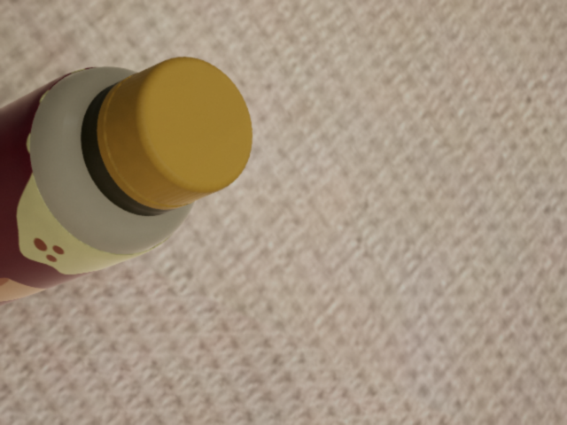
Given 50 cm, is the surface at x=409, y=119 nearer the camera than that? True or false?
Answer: False.
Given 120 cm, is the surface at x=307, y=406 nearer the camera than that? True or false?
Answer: True.
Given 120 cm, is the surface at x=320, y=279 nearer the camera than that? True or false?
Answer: True.
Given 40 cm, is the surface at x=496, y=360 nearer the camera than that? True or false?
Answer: False.
